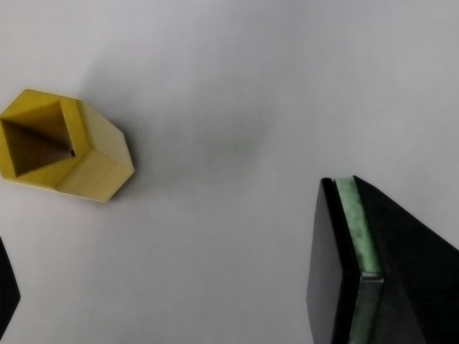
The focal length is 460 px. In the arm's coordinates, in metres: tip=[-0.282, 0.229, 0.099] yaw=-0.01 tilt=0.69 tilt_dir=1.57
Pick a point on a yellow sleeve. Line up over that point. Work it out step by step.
Yellow sleeve: pixel (25, 148)
Where the gripper would land: (204, 232)
Gap right in the image ≈ -0.047 m
Gap up in the image ≈ 0.024 m
Image right, in the arm's axes = (cos(yaw), sin(yaw)) = (cos(-0.01), sin(-0.01)) = (1.000, -0.010)
Image up, in the arm's axes = (-sin(yaw), cos(yaw)) = (0.010, 1.000)
Move = gap right * image right + gap up * image up = -0.047 * (1.000, -0.010) + 0.024 * (0.010, 1.000) = (-0.047, 0.024) m
Target = tip + move = (-0.282, 0.229) + (-0.047, 0.024) = (-0.329, 0.253) m
Distance to move = sqrt((-0.047)^2 + 0.024^2) = 0.053 m
Lined up to begin with (within 0.02 m)? 0.053 >= 0.02, so no
